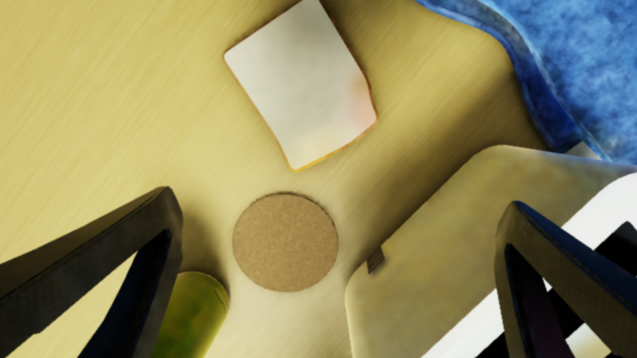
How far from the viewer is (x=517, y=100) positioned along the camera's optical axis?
0.31 metres

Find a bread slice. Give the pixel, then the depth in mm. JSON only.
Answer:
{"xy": [305, 125], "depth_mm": 307}

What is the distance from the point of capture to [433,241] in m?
0.25

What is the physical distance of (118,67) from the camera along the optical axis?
0.33 meters

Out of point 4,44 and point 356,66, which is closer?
point 356,66

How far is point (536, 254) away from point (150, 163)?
0.33 m

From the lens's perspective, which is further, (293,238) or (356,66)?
(293,238)

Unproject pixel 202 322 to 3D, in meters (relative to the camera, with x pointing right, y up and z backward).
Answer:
(-0.093, -0.117, -0.289)

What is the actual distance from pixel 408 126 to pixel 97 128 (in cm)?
28.4

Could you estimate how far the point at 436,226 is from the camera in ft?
0.87

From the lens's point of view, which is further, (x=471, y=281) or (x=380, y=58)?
(x=380, y=58)

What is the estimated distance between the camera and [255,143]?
1.087ft

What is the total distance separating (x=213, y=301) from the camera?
31.9 centimetres

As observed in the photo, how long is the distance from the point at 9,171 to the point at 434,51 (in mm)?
404

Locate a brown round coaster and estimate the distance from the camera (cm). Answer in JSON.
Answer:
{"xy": [286, 253], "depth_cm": 34.0}

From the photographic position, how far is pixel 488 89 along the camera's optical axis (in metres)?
0.31

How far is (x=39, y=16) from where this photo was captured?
325mm

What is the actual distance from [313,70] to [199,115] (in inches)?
4.47

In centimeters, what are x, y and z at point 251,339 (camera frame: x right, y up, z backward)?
(-6.7, -16.6, -36.0)
